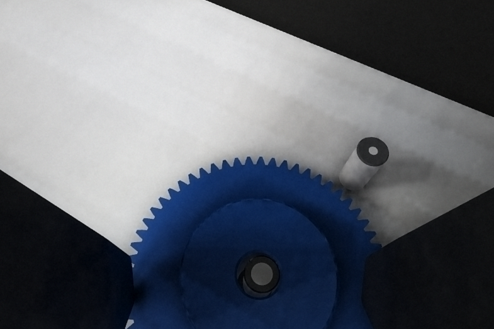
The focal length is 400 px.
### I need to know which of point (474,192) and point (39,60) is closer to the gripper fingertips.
Point (474,192).

